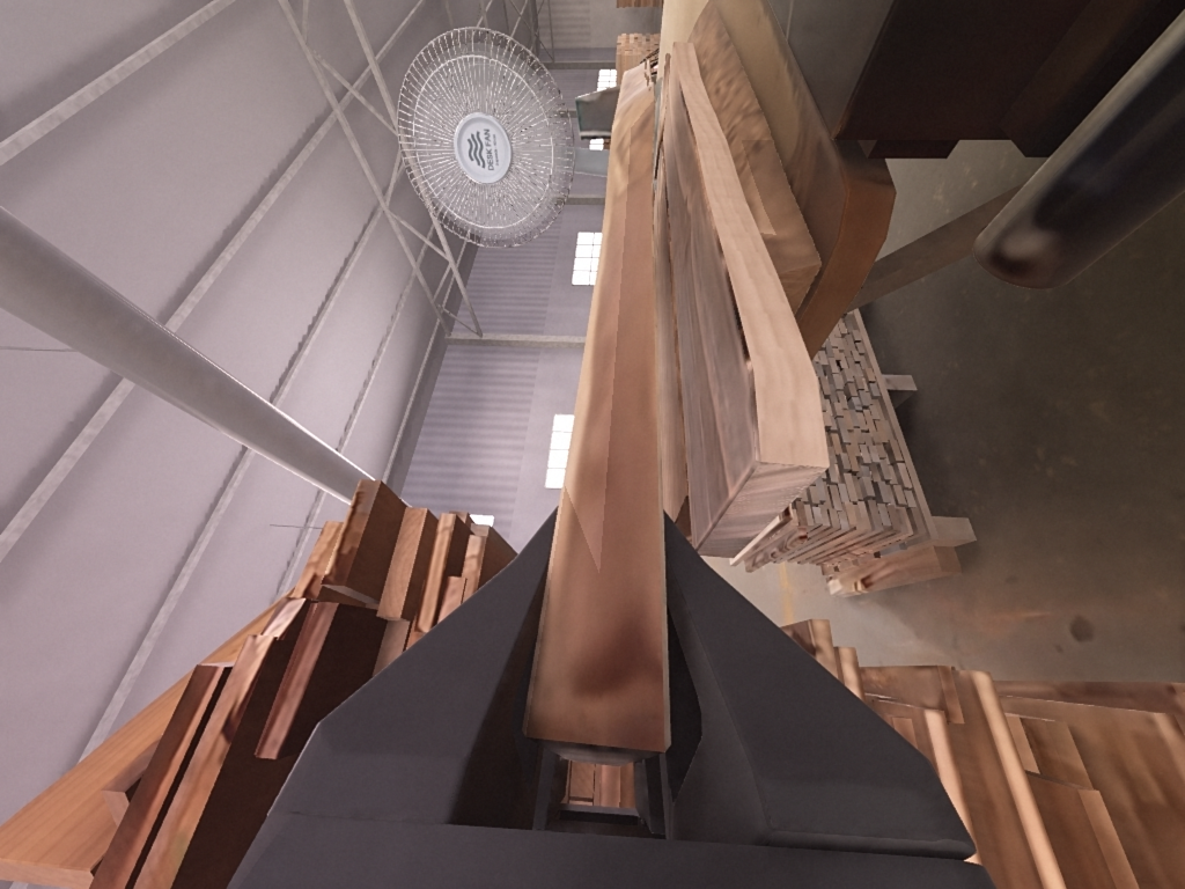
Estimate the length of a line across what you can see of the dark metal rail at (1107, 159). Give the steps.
Real size ≈ 2.9 cm
Endpoints: (1074, 130), (1161, 209)
Apparent size = √((1161 - 1074)² + (209 - 130)²) = 118 px
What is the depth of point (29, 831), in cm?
23.8
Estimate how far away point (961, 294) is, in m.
1.10
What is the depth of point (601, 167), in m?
0.88
